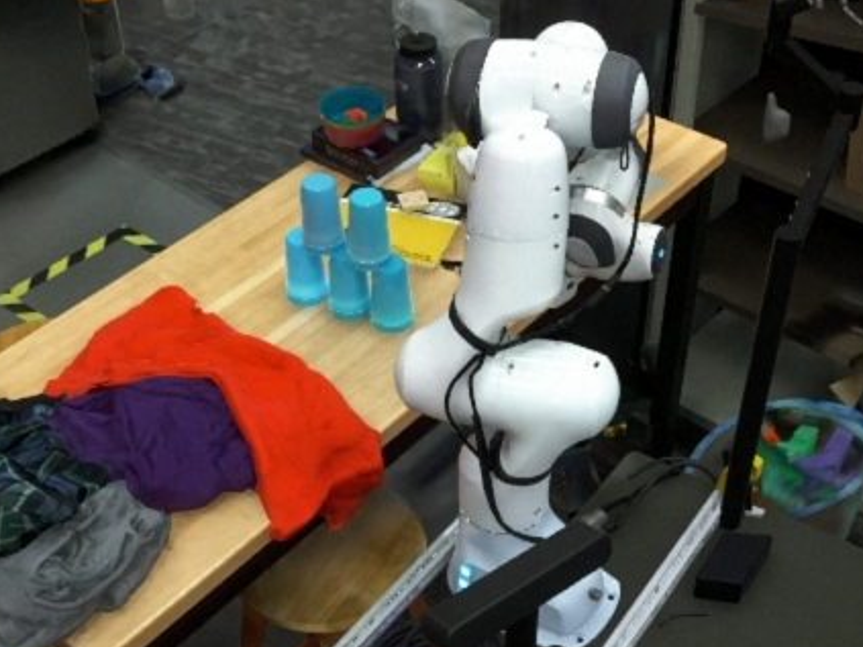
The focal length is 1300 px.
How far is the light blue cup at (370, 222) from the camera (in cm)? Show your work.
Physical size ~ 13.1 cm
Opposite edges: (370, 187), (370, 271)
Apparent size = 271 - 187 = 84 px
Distance from the camera = focal length * physical size / apparent size = 1300 * 13.1 / 84 = 202.7 cm
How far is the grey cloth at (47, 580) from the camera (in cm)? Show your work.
Physical size ~ 12.7 cm
Opposite edges: (28, 545), (75, 632)
Apparent size = sqrt((75 - 28)**2 + (632 - 545)**2) = 99 px
Distance from the camera = focal length * physical size / apparent size = 1300 * 12.7 / 99 = 166.8 cm
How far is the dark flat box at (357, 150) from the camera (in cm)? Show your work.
Physical size ~ 18.6 cm
Opposite edges: (322, 154), (420, 145)
Apparent size = sqrt((420 - 322)**2 + (154 - 145)**2) = 98 px
Distance from the camera = focal length * physical size / apparent size = 1300 * 18.6 / 98 = 246.7 cm
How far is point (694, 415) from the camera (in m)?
3.37
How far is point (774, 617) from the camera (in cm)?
162.7
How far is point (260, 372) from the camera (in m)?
2.02
